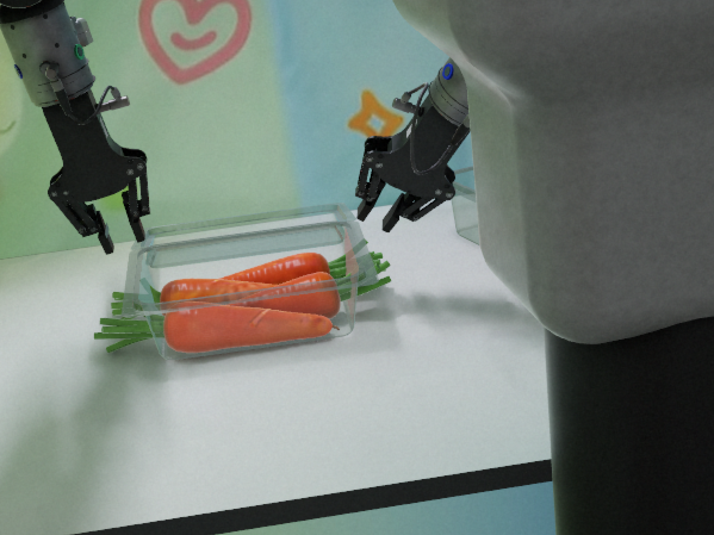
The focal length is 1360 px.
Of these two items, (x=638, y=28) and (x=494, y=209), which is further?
(x=494, y=209)

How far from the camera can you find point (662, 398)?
0.775 m

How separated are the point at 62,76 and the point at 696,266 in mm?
612

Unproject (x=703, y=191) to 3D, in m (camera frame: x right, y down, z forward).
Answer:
(0.184, -0.040, 0.721)

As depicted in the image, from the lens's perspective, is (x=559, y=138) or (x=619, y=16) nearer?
(x=619, y=16)

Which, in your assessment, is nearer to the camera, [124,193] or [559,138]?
[559,138]

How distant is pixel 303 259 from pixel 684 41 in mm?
635

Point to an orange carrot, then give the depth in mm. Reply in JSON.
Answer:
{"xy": [128, 327], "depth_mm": 1178}

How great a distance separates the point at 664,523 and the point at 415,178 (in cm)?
47.5

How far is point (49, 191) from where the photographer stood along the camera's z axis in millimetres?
1197

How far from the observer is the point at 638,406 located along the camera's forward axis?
2.560ft

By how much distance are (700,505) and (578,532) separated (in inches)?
3.14

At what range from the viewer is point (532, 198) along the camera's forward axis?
72.7 cm

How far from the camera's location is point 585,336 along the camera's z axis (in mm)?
749

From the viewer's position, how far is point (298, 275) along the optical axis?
1.254 m

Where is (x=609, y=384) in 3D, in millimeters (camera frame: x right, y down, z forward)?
(145, 67, 783)

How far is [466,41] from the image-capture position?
667mm

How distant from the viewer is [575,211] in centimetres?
71.4
